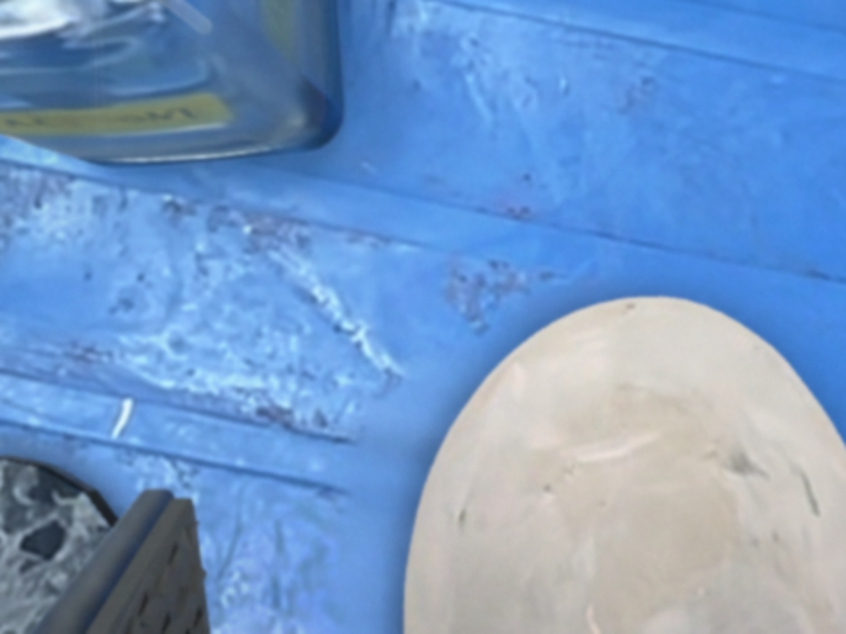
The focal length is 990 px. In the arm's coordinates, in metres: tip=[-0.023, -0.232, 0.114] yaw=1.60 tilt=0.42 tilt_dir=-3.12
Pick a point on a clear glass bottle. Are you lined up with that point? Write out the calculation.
Clear glass bottle: pixel (225, 9)
Where the gripper would land: (554, 471)
Offset right in the image ≈ -0.045 m
Offset up in the image ≈ 0.072 m
Image right, in the arm's axes = (cos(yaw), sin(yaw)) = (cos(1.60), sin(1.60)) = (-0.029, 1.000)
Image up, in the arm's axes = (-sin(yaw), cos(yaw)) = (-1.000, -0.029)
Move = offset right × image right + offset up × image up = -0.045 × (-0.029, 1.000) + 0.072 × (-1.000, -0.029) = (-0.071, -0.047) m
Goal = tip + move = (-0.023, -0.232) + (-0.071, -0.047) = (-0.094, -0.279) m
Length of the move = √((-0.071)² + (-0.047)²) = 0.085 m
Lined up (within 0.02 m)? 0.085 ≥ 0.02, so no
